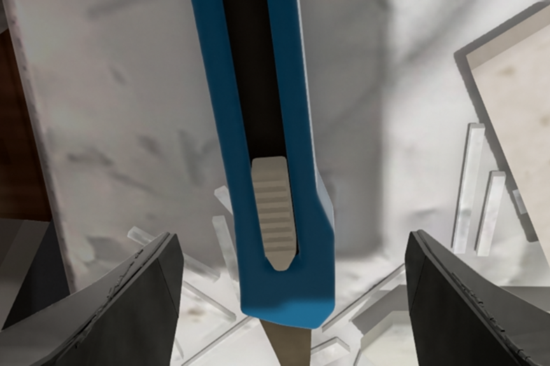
Prompt: Do you know how far the fingertips are from the blue utility knife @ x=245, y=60? Round it.
Response: 4 centimetres

Prompt: Would moving the gripper 5 centimetres in its pointing direction leave it still before the thin white strip @ x=491, y=219?
Response: no

Prompt: Teleop check — nudging the hand 5.3 centimetres forward, would it still be short of the point at x=280, y=116?
Response: no

Prompt: Looking at the image, is the thin white strip @ x=491, y=219 situated on the gripper's left or right?
Response: right

Prompt: How far does the arm still need to advance before the fingertips are even with the point at x=262, y=258? Round it.
Response: 1 centimetre

Prompt: Gripper aimed at the point at x=221, y=91, within 5 centimetres?
Response: yes

